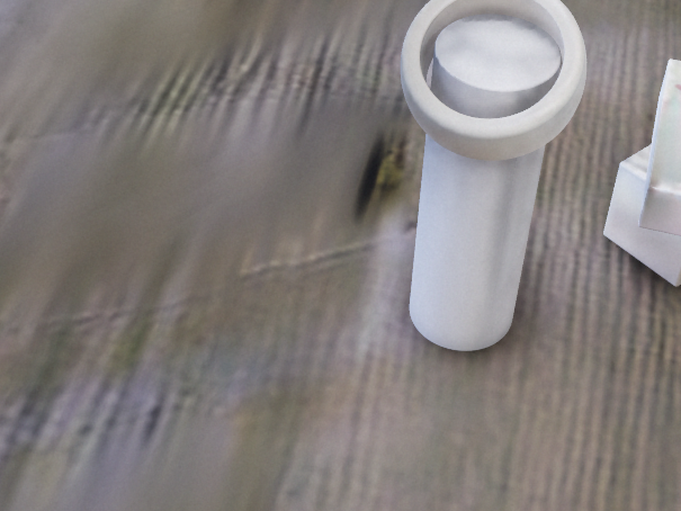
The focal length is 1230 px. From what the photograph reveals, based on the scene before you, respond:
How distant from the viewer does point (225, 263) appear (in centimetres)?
36.2

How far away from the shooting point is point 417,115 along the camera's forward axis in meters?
0.28

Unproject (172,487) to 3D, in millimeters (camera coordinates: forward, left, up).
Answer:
(307, 42, -58)

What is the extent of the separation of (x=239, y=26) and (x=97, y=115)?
0.225 ft

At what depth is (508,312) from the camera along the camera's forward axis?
1.104 feet

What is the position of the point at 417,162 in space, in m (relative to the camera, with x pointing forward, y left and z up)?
(0.396, -0.025, 0.030)

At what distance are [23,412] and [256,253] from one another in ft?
0.27

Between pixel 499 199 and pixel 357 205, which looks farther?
pixel 357 205

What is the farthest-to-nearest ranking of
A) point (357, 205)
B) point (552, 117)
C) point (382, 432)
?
1. point (357, 205)
2. point (382, 432)
3. point (552, 117)

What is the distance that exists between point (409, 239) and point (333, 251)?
0.02 m

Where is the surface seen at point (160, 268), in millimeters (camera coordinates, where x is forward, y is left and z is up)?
(360, 53, -4)

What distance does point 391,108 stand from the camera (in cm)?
41.5

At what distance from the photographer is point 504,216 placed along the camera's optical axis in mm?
304

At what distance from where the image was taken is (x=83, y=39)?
437 millimetres

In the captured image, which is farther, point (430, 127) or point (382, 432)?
point (382, 432)

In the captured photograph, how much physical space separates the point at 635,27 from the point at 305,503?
23.6 cm

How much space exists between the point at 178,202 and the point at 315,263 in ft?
0.16

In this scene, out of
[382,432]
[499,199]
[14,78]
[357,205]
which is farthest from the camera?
[14,78]

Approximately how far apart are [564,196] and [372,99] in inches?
2.97

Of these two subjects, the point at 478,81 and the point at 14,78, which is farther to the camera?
the point at 14,78

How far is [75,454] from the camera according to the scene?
0.31 m

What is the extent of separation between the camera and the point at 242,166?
392 mm

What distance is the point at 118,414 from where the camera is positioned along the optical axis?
12.70 inches
